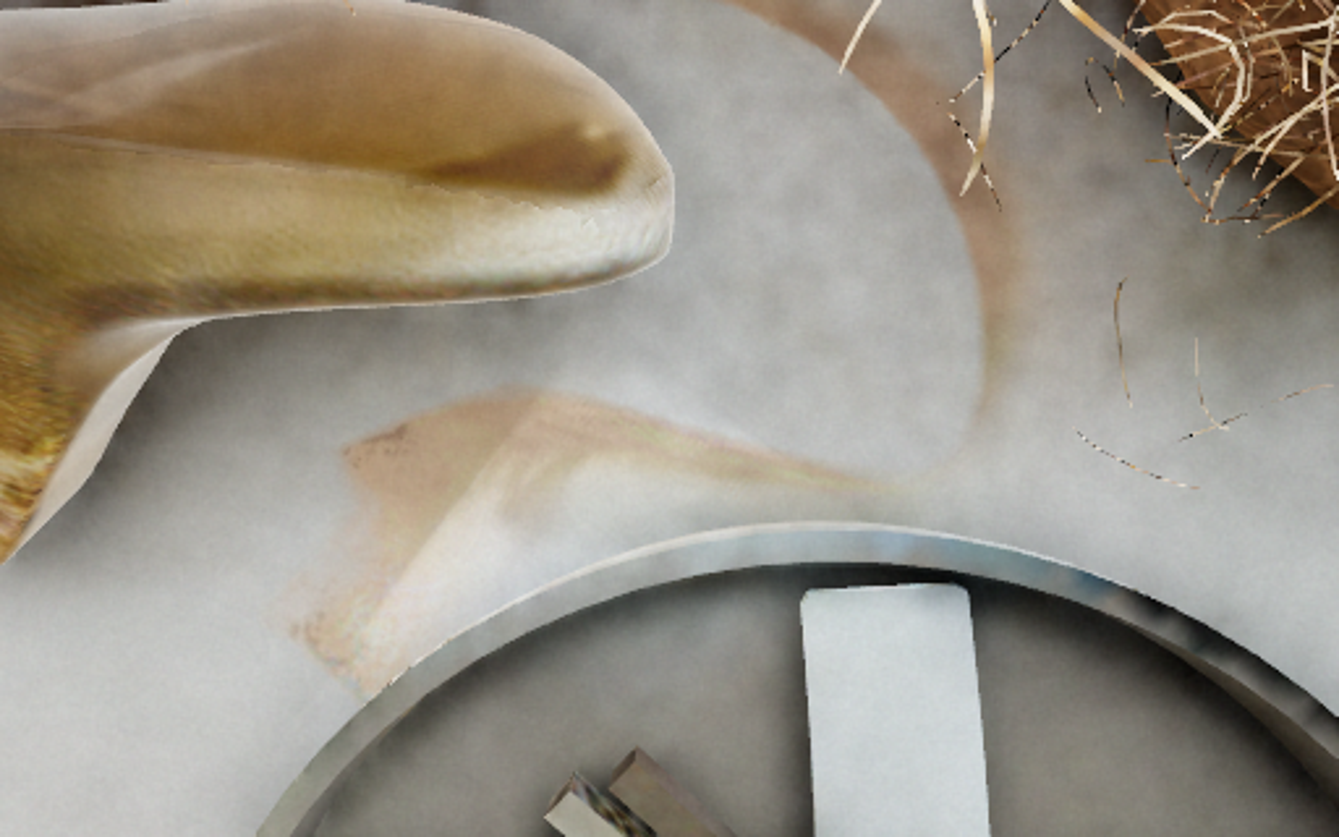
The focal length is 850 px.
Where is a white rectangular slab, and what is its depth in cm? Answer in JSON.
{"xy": [887, 647], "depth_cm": 14.8}
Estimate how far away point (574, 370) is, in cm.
16.3
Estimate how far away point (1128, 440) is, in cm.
15.9
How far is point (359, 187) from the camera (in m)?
0.088
